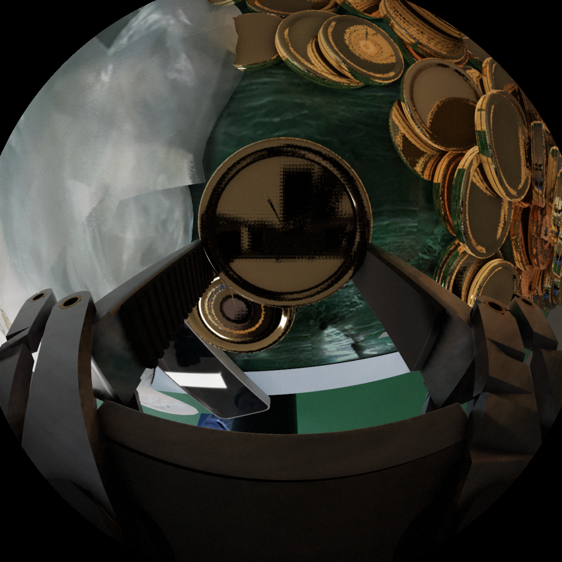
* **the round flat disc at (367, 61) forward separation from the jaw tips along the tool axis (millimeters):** 15
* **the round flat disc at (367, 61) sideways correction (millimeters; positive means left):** -52
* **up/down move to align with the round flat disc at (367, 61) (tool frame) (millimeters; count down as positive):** -126
